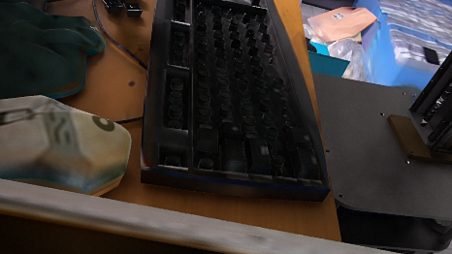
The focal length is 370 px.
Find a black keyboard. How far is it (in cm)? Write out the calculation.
Pixel: (208, 65)
Edge pixels: (147, 67), (306, 83)
Apparent span = √((306 − 147)² + (83 − 67)²) = 160 px
Real span ≈ 16.2 cm
Depth = focal length × real span / apparent span = 370 × 16.2 / 160 = 37.5 cm
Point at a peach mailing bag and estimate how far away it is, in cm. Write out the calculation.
Pixel: (337, 27)
Edge pixels: (315, 32), (372, 13)
Apparent span = √((372 − 315)² + (32 − 13)²) = 60 px
Real span ≈ 35.5 cm
Depth = focal length × real span / apparent span = 370 × 35.5 / 60 = 218.9 cm
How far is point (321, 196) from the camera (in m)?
0.279
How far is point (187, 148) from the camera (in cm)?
27.0
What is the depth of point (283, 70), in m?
0.388
